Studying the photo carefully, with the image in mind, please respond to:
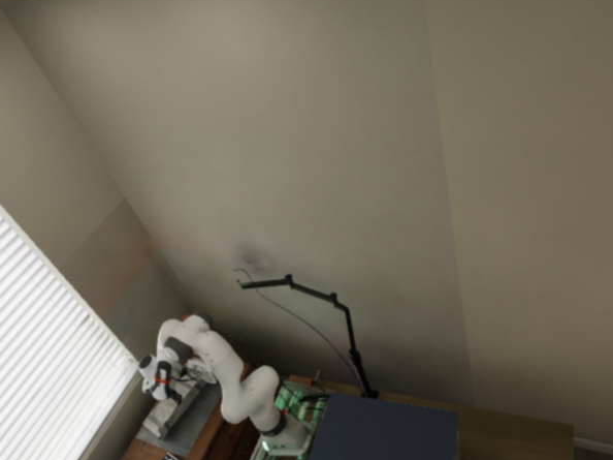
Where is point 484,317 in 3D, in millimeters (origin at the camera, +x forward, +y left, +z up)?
(2116, -746, -367)

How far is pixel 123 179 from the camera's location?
240.1 cm

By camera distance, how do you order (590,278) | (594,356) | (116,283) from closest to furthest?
(590,278) → (594,356) → (116,283)

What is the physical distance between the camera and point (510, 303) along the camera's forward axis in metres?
1.995

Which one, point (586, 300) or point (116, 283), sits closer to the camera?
point (586, 300)

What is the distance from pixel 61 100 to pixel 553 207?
196.4 cm

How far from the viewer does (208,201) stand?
226.8 cm

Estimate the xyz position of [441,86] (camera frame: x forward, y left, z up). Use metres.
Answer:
(1.464, -0.389, 0.414)

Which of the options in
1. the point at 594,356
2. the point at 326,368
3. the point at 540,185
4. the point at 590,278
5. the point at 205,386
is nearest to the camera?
the point at 540,185

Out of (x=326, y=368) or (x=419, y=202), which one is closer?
(x=419, y=202)

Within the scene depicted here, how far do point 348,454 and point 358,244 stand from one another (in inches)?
31.29

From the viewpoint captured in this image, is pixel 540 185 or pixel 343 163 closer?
pixel 540 185

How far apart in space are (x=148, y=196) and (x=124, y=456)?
1.265 m

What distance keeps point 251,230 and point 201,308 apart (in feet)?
3.129

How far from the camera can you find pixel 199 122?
1942mm

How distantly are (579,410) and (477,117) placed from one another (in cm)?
162.3

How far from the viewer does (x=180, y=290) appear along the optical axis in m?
2.902

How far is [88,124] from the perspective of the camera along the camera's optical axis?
7.250 ft

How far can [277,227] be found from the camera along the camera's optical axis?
221.9cm

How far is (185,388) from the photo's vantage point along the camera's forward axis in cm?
267.1

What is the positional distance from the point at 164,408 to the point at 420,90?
2031 mm

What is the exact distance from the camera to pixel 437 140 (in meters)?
1.596

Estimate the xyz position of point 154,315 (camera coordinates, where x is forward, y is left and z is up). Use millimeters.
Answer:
(2731, 815, -459)
